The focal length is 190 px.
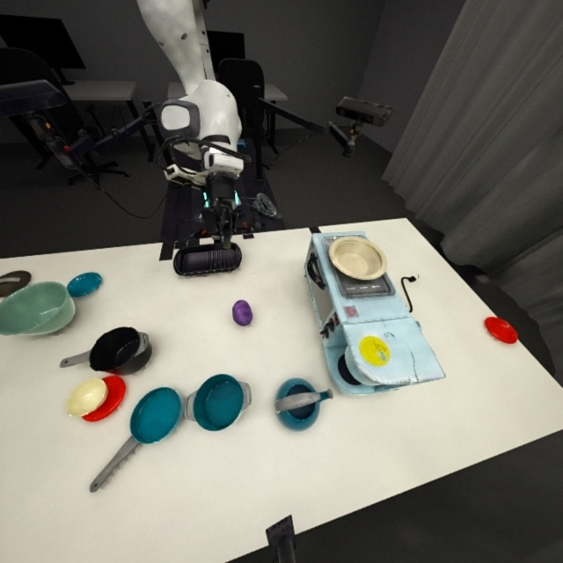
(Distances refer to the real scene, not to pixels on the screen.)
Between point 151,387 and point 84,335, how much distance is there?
11.21 inches

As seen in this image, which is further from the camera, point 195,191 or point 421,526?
point 195,191

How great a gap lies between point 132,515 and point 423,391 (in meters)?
0.750

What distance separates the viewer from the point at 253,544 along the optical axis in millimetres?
379

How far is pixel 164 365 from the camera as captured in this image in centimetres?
55.3

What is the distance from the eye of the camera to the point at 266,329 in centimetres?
63.4

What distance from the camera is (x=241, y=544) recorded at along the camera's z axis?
37.9 cm

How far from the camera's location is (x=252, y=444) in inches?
18.33

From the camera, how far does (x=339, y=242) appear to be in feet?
1.828

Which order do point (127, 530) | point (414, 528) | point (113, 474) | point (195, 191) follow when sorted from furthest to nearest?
1. point (195, 191)
2. point (414, 528)
3. point (113, 474)
4. point (127, 530)

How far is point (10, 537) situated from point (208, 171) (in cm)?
82.1

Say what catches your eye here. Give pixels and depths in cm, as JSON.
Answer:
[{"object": "teal kettle", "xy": [292, 406], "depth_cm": 41.0}, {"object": "black pot", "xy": [133, 356], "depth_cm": 48.8}, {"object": "light blue toaster oven", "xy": [386, 332], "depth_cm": 43.2}, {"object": "teal plate", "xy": [75, 289], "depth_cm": 67.0}, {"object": "teal frying pan", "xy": [160, 408], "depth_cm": 49.3}, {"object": "beige bowl", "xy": [359, 260], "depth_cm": 56.8}]

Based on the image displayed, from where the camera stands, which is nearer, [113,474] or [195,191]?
[113,474]

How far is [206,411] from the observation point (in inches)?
19.54

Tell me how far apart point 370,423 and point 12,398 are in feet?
3.013

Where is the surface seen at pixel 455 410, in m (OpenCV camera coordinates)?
(0.482, 0.357, 0.534)

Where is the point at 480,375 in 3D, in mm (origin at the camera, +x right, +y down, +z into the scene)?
(614, 289, 593)

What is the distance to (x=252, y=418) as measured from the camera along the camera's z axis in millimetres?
495
